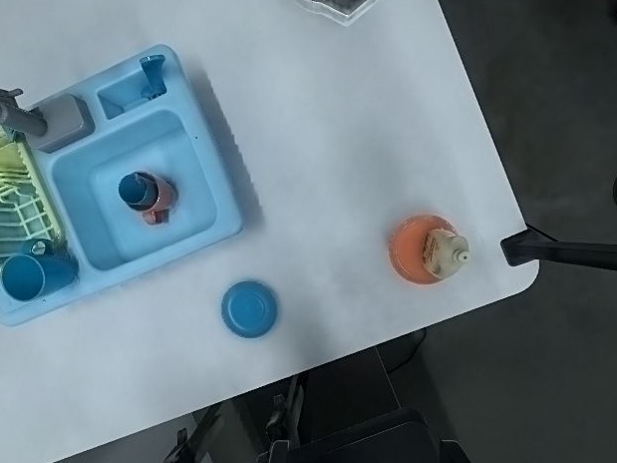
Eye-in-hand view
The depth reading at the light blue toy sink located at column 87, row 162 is 14.5 inches.
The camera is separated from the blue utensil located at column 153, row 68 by 12.0 inches.
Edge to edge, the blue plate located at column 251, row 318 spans 3.9 inches.
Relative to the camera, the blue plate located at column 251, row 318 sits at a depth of 16.8 inches.
